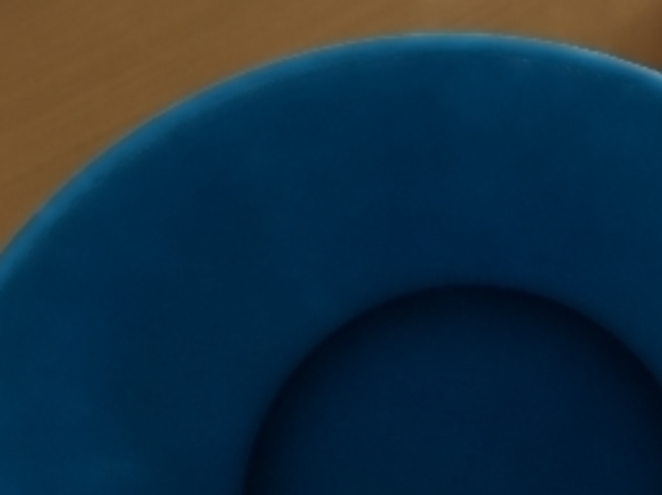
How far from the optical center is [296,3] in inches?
12.28

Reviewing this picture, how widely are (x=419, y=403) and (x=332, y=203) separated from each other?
0.051 meters

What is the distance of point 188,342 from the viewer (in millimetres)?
153

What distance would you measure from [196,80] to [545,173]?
0.182 m

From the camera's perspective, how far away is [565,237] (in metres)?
0.158

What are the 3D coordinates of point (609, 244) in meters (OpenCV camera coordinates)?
(0.027, 0.000, 0.154)

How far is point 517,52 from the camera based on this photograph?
107 mm

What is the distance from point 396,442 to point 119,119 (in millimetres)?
141

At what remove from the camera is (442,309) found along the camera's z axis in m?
0.191

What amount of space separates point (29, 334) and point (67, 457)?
0.020 metres

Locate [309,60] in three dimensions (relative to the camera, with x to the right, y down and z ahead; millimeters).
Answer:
(-1, -13, 108)

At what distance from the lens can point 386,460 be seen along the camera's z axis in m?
0.190

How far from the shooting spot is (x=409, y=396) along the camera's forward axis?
190 millimetres

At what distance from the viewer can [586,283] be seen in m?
0.173

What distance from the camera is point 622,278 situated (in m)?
0.163

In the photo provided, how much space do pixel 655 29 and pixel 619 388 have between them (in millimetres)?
134

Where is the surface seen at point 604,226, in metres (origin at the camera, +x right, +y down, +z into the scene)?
(0.025, -0.002, 0.148)

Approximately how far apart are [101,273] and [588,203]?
45 millimetres
